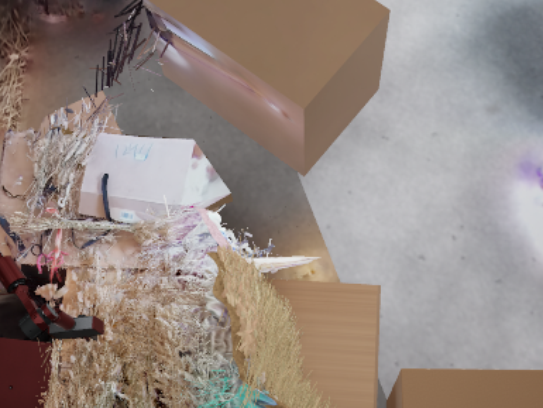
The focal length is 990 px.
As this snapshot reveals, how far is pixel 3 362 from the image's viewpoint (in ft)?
11.300

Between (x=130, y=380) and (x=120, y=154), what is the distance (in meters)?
0.783

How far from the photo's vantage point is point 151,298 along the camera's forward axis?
3.184m

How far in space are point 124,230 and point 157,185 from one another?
0.198 meters

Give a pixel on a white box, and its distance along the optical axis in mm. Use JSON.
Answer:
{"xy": [131, 174], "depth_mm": 3388}

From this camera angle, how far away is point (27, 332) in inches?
114.19

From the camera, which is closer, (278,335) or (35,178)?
(278,335)

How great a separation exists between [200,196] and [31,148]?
63.3 cm

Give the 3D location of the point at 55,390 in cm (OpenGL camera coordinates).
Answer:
(-70.2, -60.6, -317.6)

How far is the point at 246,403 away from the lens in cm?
288.9

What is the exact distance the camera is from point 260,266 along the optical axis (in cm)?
320.6

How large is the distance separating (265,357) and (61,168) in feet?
3.408

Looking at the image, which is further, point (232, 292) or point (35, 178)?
point (35, 178)

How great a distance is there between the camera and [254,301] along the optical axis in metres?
3.066

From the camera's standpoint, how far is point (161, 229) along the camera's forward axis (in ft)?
10.884

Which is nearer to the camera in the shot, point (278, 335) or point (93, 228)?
point (278, 335)

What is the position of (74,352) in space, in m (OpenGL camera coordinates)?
(-0.653, -0.490, -3.233)

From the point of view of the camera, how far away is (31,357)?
3.447 meters
